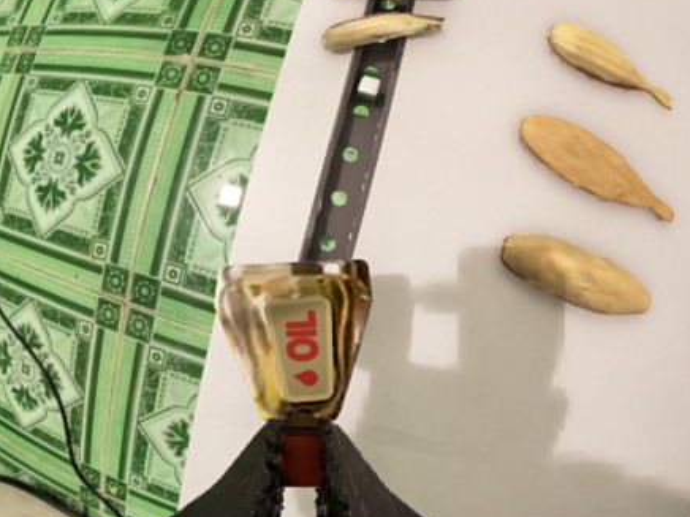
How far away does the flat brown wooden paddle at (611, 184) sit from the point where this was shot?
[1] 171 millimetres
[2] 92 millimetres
[1] 171 millimetres
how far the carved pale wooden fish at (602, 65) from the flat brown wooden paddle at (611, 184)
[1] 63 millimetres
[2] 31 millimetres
[1] 63 millimetres
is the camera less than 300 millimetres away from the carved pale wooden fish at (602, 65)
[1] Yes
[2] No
[1] Yes
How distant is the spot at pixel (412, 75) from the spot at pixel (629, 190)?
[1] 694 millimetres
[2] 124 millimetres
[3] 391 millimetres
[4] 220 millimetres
[2] 124 millimetres
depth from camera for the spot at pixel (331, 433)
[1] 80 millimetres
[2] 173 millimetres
[1] 80 millimetres
